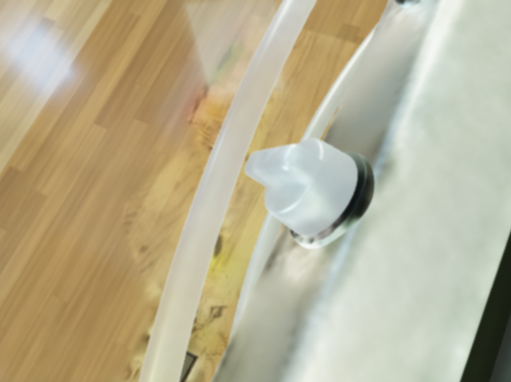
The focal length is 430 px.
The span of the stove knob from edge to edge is 4 cm.
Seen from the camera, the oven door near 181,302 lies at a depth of 26 cm.
